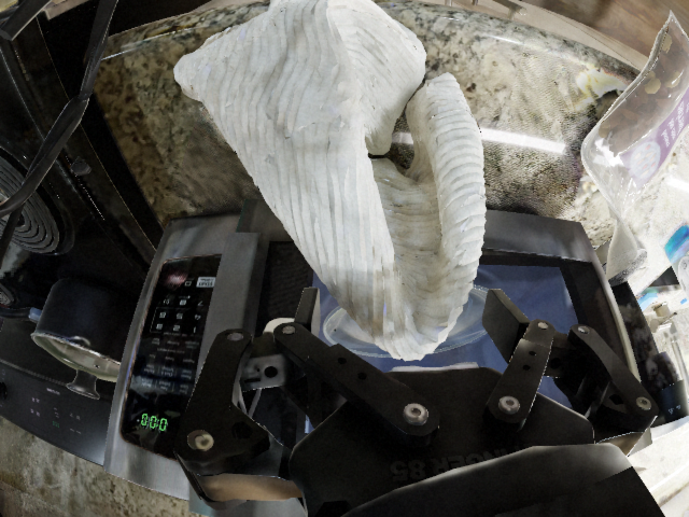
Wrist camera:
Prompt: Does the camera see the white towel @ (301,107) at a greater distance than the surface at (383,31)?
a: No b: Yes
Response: a

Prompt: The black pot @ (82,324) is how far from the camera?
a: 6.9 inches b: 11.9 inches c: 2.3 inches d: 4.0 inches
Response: b

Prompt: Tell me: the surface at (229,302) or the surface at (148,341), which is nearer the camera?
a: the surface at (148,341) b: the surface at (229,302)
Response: b

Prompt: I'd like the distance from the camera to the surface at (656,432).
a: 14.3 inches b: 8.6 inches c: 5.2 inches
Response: b

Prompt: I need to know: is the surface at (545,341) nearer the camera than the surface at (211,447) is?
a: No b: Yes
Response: a

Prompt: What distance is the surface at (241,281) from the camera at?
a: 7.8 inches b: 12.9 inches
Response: a

